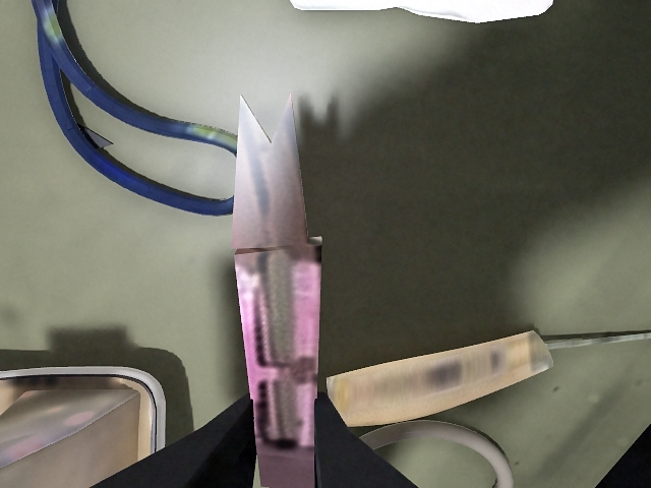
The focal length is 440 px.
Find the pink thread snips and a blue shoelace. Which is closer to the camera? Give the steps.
Pink thread snips: pixel (282, 411), depth ≈ 12.5 cm
Blue shoelace: pixel (55, 44), depth ≈ 15.3 cm
Comparison: 12.5 < 15.3
Closer to the camera: pink thread snips
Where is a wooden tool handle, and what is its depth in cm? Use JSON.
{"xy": [376, 383], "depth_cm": 18.1}
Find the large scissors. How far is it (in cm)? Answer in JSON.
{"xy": [502, 468], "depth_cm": 20.7}
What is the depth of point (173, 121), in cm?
16.6
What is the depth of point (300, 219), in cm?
11.1
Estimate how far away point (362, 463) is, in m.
0.08
